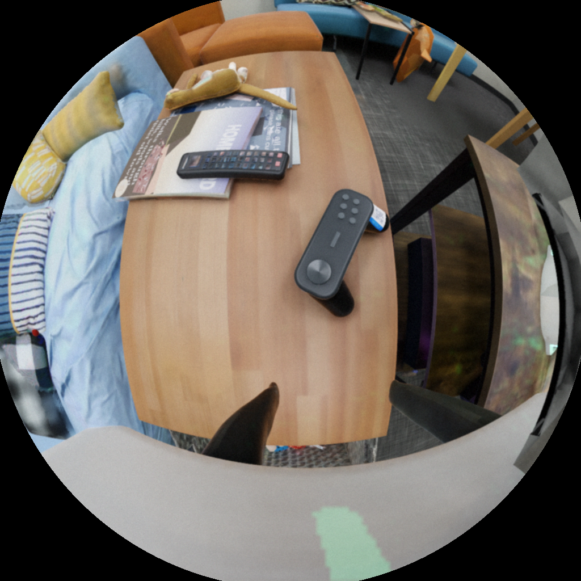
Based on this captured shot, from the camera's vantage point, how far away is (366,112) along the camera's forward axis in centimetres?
76.5

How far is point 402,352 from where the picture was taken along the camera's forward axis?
58.0 centimetres

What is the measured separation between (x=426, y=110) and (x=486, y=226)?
4.498ft

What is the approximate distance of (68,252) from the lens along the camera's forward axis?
0.326 m

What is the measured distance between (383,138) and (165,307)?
112.9 centimetres

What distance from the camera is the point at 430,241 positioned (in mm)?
495

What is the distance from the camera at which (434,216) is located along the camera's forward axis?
361 millimetres

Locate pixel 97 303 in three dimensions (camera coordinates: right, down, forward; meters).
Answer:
(-0.519, 0.034, 0.379)

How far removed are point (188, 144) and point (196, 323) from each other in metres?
0.303

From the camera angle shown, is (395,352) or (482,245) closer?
(395,352)

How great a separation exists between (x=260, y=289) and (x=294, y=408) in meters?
0.173

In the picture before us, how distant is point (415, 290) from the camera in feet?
1.761

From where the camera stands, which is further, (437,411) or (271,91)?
(271,91)

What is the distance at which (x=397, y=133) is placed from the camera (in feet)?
2.476

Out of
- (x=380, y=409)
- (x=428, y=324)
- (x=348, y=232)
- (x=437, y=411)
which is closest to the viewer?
(x=437, y=411)

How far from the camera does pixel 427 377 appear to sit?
1.158ft

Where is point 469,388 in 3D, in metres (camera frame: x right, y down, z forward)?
(0.440, 0.242, 0.327)

